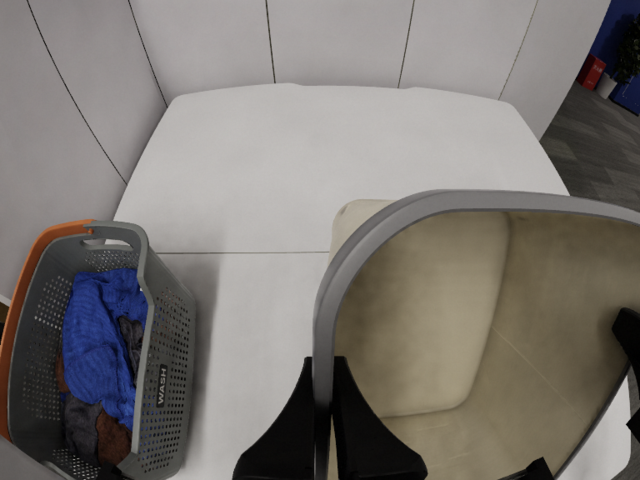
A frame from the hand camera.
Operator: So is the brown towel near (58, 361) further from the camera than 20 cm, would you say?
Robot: yes
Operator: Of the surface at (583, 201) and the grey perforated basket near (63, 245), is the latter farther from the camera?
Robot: yes
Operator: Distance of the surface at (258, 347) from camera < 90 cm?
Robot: yes
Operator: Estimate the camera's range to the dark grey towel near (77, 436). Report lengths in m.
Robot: ~0.253 m
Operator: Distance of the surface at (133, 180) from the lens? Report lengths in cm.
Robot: ~60.5 cm
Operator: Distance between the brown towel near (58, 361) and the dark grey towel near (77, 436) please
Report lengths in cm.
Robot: ~13.0 cm
